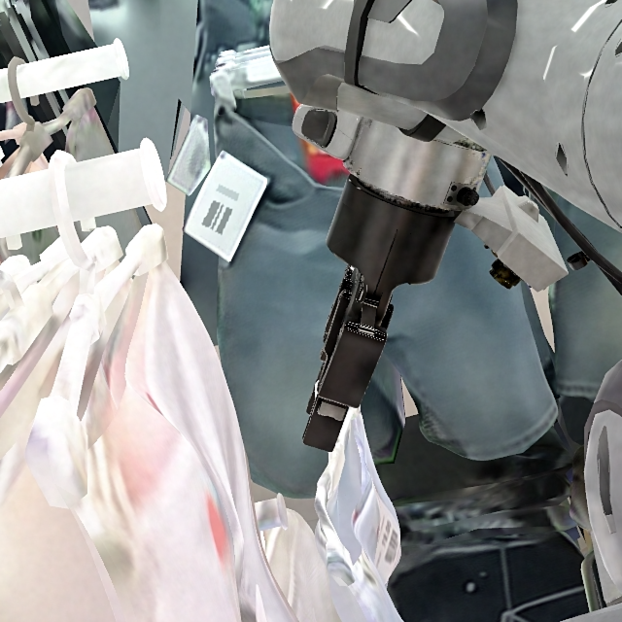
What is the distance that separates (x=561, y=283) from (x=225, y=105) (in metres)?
0.58

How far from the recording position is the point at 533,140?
0.51 m

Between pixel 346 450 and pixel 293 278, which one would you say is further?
pixel 293 278

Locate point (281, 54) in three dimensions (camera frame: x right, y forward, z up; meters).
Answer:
(-0.016, 0.698, 0.134)

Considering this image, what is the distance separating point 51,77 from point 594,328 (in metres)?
1.35

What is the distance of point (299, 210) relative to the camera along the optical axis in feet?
6.08

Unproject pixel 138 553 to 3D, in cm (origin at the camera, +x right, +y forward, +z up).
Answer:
(-4.7, 36.6, -6.7)

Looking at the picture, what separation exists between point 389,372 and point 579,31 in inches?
60.30

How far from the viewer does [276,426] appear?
1.96 metres

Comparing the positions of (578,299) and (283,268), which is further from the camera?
(578,299)

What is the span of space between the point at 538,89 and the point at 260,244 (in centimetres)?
139.4

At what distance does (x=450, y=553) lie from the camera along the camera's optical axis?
246.9cm

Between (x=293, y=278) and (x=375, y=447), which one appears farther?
(x=375, y=447)

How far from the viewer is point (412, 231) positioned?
818 mm

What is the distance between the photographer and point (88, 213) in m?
0.46

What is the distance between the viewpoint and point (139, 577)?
1.180 feet

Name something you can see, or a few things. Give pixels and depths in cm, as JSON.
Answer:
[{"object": "lavender garment", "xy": [347, 555], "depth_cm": 79.4}, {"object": "white clothes rack", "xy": [99, 184], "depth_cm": 45.0}]

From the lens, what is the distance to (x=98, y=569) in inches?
13.84
